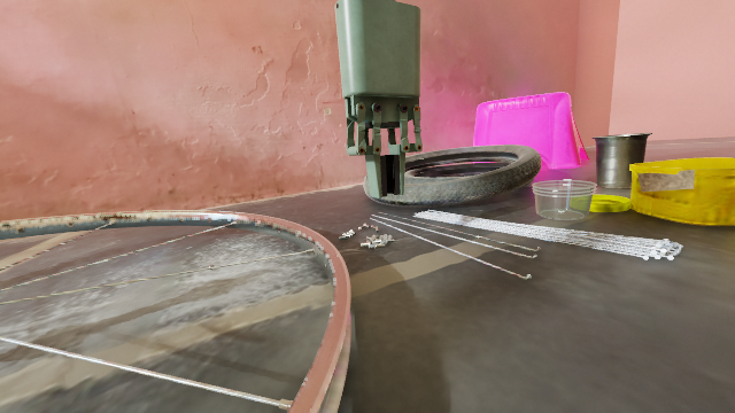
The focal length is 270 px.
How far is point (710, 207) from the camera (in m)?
0.313
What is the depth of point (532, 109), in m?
0.894
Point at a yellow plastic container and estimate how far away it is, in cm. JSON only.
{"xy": [685, 194], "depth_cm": 32.6}
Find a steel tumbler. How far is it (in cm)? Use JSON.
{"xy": [608, 170], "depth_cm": 53.6}
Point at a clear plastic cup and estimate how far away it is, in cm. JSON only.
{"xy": [567, 194], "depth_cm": 37.6}
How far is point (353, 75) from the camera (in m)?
0.284
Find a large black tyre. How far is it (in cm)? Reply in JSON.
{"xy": [465, 189], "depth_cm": 50.6}
